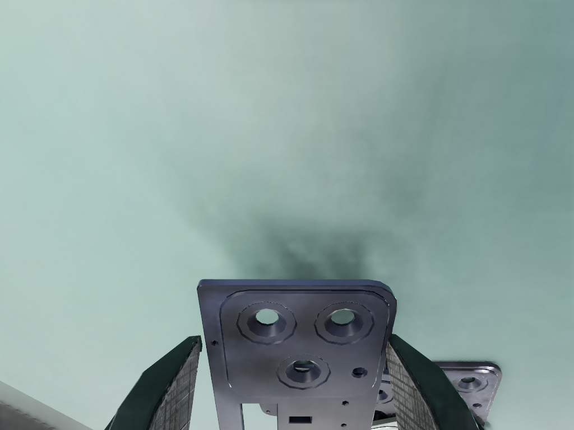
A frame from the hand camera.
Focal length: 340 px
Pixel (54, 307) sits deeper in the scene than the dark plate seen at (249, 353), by 2.7 in.
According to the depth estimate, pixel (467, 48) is 3.3 in from the camera.
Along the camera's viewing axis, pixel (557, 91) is 3.4 in out.
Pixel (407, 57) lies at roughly 3.4 in from the camera.
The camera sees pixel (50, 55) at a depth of 3.7 in.
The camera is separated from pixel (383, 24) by 3.2 in.
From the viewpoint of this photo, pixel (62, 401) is 8.6 in away.
